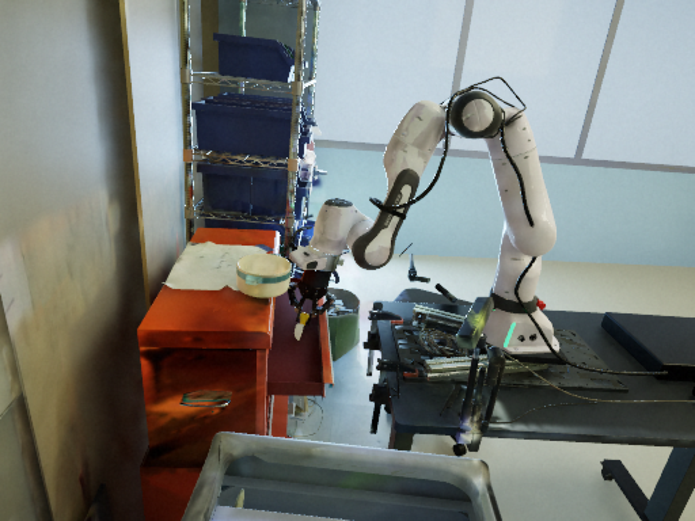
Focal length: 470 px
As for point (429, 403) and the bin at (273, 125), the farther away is the bin at (273, 125).
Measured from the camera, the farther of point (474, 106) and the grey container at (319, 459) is point (474, 106).
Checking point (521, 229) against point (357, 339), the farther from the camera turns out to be point (357, 339).
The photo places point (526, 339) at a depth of 1.29 m.
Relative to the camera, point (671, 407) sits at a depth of 1.23 m.
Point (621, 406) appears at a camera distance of 1.21 m.
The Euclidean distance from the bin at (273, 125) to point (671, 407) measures 1.37 m.
